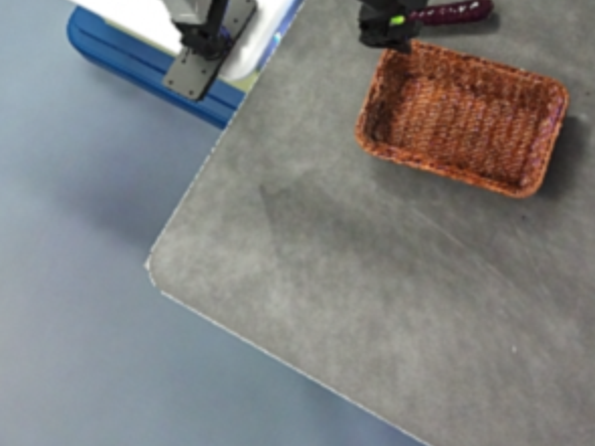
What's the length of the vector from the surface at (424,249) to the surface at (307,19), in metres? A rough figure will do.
0.4
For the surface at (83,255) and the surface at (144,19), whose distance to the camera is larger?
surface at (83,255)
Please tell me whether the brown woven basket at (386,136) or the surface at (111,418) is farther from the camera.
surface at (111,418)
